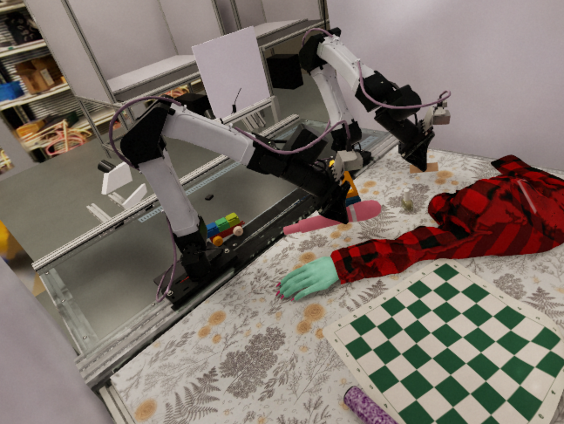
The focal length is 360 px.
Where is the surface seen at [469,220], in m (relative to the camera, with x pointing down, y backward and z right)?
(0.017, -0.756, 0.394)

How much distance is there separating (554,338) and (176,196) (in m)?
0.739

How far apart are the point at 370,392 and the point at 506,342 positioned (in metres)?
0.254

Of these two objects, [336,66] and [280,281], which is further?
[336,66]

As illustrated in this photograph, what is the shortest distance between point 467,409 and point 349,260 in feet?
1.140

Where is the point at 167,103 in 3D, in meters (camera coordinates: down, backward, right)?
(-0.215, -0.716, -0.226)

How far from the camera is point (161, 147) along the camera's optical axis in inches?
30.09

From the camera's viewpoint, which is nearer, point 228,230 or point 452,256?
point 452,256

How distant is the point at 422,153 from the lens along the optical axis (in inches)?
38.36

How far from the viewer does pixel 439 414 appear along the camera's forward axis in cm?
56.4

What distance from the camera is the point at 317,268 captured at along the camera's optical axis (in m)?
0.833

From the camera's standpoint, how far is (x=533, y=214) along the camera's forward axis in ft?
2.530

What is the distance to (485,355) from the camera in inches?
24.52

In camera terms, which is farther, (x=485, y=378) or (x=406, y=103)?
(x=406, y=103)

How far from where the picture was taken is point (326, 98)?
111.1 centimetres

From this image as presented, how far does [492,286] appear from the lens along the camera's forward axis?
2.383ft

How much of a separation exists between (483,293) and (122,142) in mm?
759
